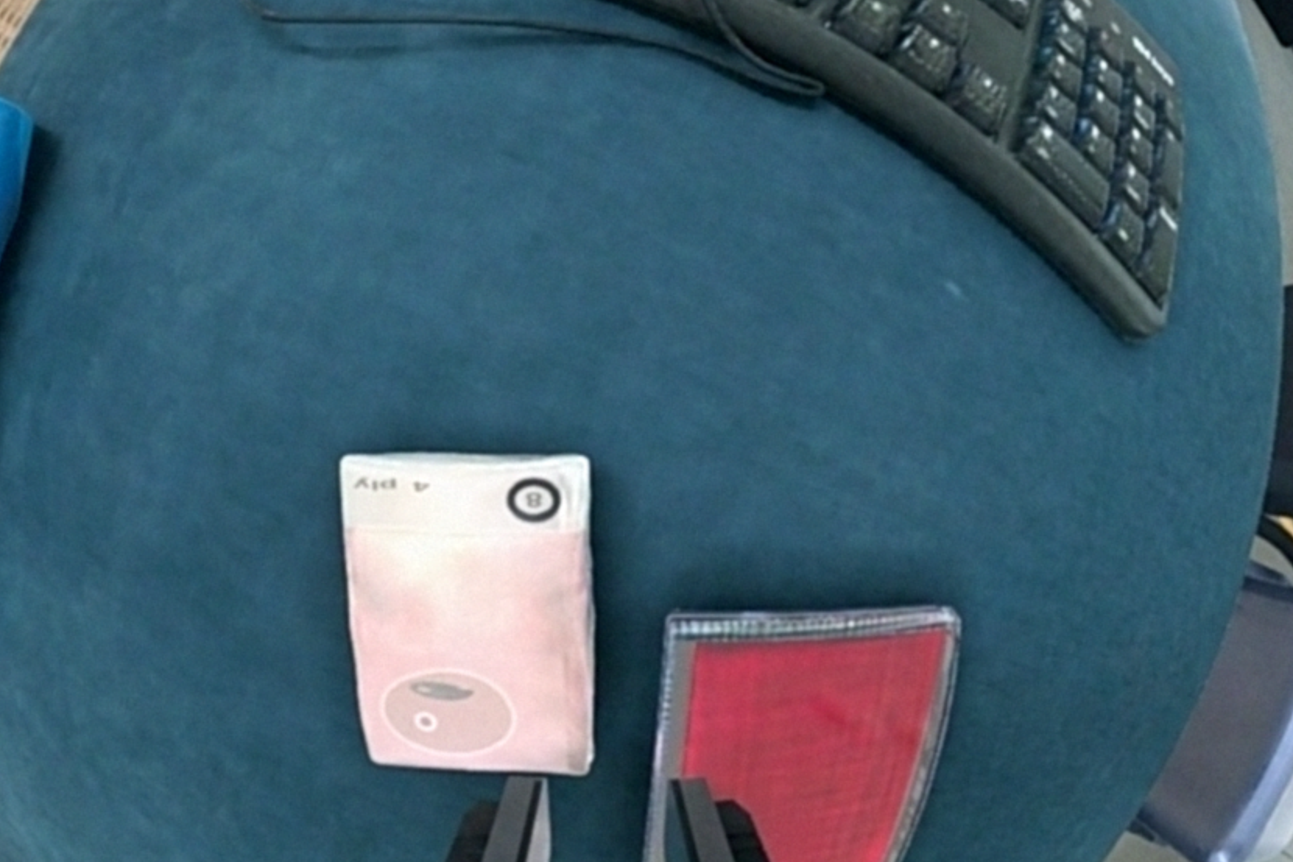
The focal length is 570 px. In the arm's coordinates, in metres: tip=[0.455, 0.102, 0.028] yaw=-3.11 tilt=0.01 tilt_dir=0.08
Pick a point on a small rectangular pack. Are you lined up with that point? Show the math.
Small rectangular pack: at (489, 540)
Going straight down, the gripper lands at: (607, 713)
Error right in the image ≈ -0.023 m
Error up in the image ≈ 0.053 m
Image right, in the arm's axes = (cos(yaw), sin(yaw)) = (cos(-3.11), sin(-3.11)) = (-1.000, -0.032)
Image up, in the arm's axes = (-sin(yaw), cos(yaw)) = (0.032, -1.000)
Move = error right * image right + error up * image up = -0.023 * (-1.000, -0.032) + 0.053 * (0.032, -1.000) = (0.025, -0.052) m
Target = tip + move = (0.455, 0.102) + (0.025, -0.052) = (0.480, 0.050) m
Distance to move = sqrt(0.025^2 + (-0.052)^2) = 0.058 m
Lined up (within 0.02 m)? 0.058 >= 0.02, so no
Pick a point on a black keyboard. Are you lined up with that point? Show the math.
Black keyboard: at (1027, 64)
Going straight down, the gripper lands at: (607, 713)
Error right in the image ≈ 0.133 m
Error up in the image ≈ 0.191 m
Image right, in the arm's axes = (cos(yaw), sin(yaw)) = (cos(-3.11), sin(-3.11)) = (-1.000, -0.032)
Image up, in the arm's axes = (-sin(yaw), cos(yaw)) = (0.032, -1.000)
Move = error right * image right + error up * image up = 0.133 * (-1.000, -0.032) + 0.191 * (0.032, -1.000) = (-0.127, -0.195) m
Target = tip + move = (0.455, 0.102) + (-0.127, -0.195) = (0.328, -0.093) m
Distance to move = sqrt((-0.127)^2 + (-0.195)^2) = 0.233 m
Lined up (within 0.02 m)? 0.233 >= 0.02, so no
